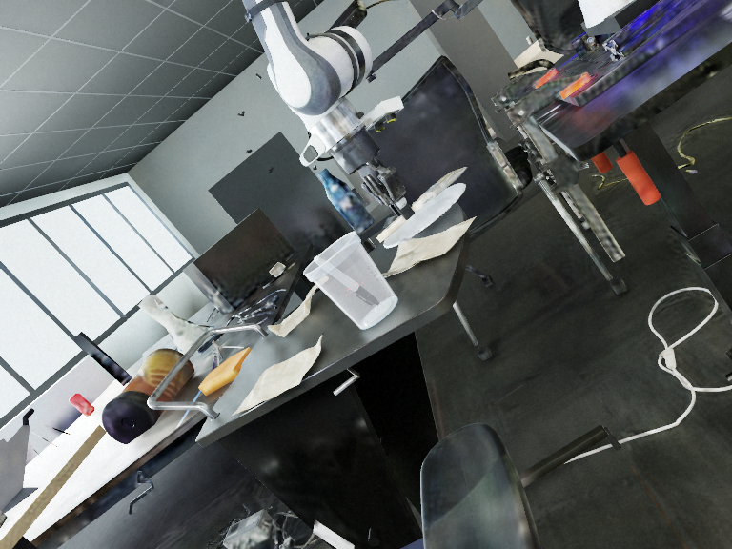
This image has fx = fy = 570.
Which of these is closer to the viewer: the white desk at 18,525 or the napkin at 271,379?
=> the napkin
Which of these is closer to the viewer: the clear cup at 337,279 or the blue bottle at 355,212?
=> the clear cup
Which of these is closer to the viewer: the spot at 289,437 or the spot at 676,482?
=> the spot at 289,437
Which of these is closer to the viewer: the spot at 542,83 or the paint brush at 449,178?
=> the spot at 542,83
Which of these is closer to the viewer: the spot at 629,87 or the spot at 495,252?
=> the spot at 629,87
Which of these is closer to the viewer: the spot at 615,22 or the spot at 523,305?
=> the spot at 615,22
